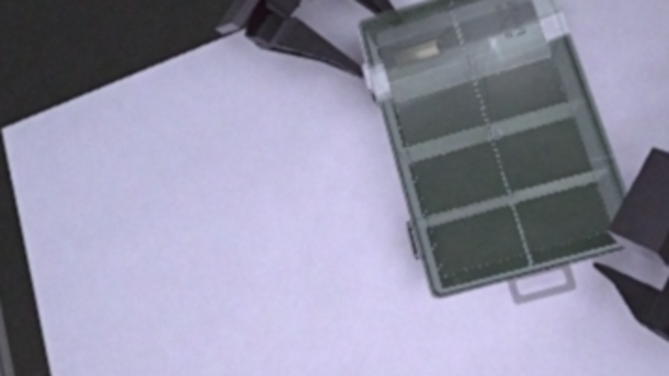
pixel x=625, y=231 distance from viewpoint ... 0.24 m
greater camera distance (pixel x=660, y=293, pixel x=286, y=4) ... Pixel x=286, y=4
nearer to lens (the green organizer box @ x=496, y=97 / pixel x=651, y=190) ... Pixel x=651, y=190
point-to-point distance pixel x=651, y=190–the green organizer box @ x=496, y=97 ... 0.15 m
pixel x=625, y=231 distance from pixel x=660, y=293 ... 0.07 m
